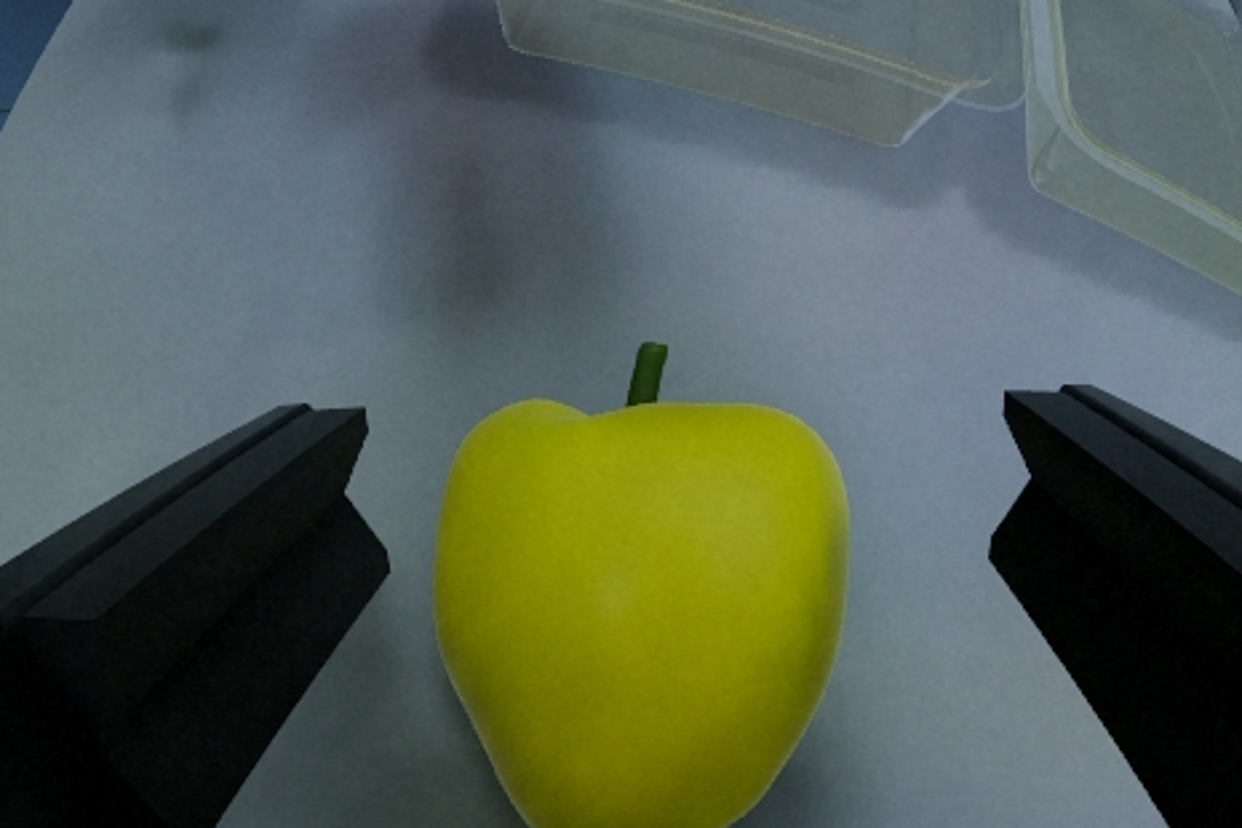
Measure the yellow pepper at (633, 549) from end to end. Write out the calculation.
Real size ≈ 7.7 cm
Opposite edges: (565, 406), (754, 806)
Size in the image = √((754 - 565)² + (806 - 406)²) = 442 px
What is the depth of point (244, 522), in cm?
6.8
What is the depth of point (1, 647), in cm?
4.4
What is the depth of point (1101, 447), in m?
0.074
